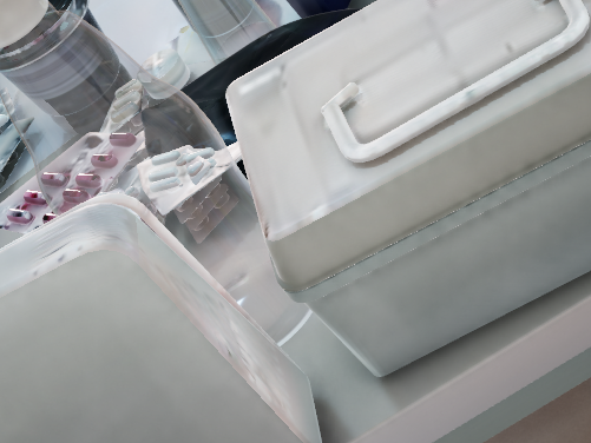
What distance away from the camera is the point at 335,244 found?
19.89 inches

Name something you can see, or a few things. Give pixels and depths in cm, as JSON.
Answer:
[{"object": "clear plastic cup", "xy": [228, 11], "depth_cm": 77.7}]

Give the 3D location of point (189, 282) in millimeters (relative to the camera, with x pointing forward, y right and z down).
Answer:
(470, -41, 24)

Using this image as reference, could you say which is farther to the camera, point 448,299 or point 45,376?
point 448,299

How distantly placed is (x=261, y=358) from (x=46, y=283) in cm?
11.9

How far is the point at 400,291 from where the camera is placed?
0.531m

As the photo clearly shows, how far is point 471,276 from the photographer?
1.756ft

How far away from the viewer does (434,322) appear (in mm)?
551

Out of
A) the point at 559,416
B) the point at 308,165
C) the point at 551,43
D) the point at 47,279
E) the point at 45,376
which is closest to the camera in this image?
the point at 47,279

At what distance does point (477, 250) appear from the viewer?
524 mm

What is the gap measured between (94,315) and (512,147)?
181 millimetres

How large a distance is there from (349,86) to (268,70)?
6.4 cm

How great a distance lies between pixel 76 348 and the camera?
0.453 metres

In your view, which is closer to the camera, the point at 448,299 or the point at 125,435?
the point at 125,435

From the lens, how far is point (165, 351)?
0.462 metres

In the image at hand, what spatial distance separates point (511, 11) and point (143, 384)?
0.226 meters

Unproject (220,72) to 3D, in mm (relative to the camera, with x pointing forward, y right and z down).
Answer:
(779, -48, -96)

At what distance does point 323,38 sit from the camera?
1.912 feet
